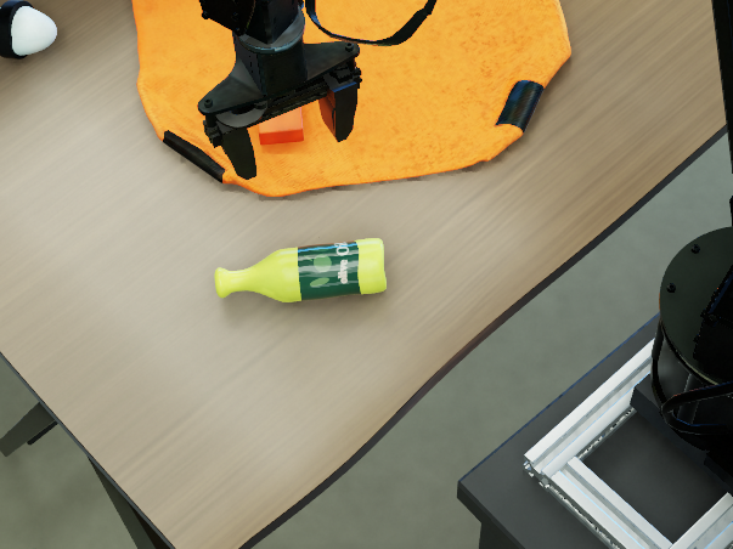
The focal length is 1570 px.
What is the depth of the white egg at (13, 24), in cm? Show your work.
Real size ≈ 3.8 cm
Opposite edges: (2, 5), (31, 53)
Apparent size = √((31 − 2)² + (53 − 5)²) = 56 px
Depth = focal length × real size ÷ apparent size = 1570 × 3.8 ÷ 56 = 106.5 cm
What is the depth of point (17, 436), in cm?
148.3
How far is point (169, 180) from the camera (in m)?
1.030
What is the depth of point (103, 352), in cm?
96.4
